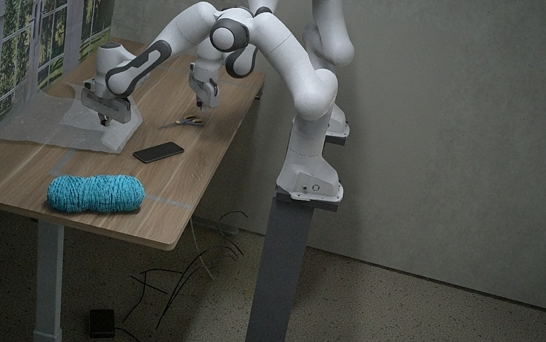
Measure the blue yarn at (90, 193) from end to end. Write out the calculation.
Physical size ≈ 27.4 cm
Opposite edges: (47, 193), (144, 193)
Size in pixels = 144 - 47 = 97 px
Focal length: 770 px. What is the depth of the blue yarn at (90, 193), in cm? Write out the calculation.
Distance from the camera = focal length * physical size / size in pixels = 770 * 27.4 / 97 = 217.5 cm
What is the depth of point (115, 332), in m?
3.077
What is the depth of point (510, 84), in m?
3.217
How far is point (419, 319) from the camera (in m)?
3.477
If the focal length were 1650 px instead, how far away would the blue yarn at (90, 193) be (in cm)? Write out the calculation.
Distance from the camera = focal length * physical size / size in pixels = 1650 * 27.4 / 97 = 466.1 cm
